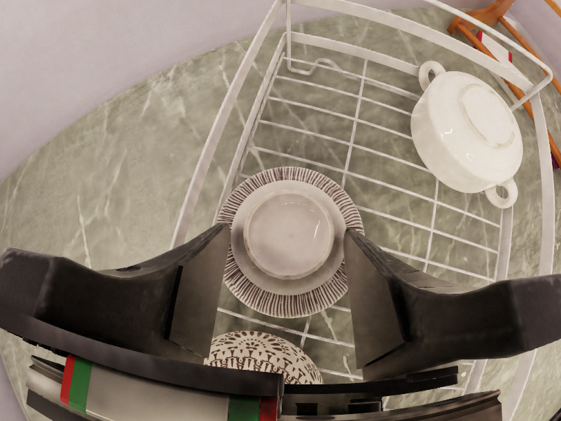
The segment joining the surface at (357, 164) and the white round container at (457, 117) has a length of 4.5 inches.
From the lens, the white round container at (457, 117) is about 6.7 inches away.
Out of the white wire dish rack at (323, 43) and the surface at (255, 271), closest to the camera is the surface at (255, 271).
From where the picture was taken, the surface at (401, 147) is about 10.5 inches away.
The real-world distance between the white wire dish rack at (323, 43) and the surface at (255, 271) is approximately 9.0 inches.
distance from the surface at (401, 147) to the surface at (465, 124) is roughly 4.0 inches
Of the surface at (199, 243) and the surface at (357, 164), the one in front from the camera's view is the surface at (199, 243).
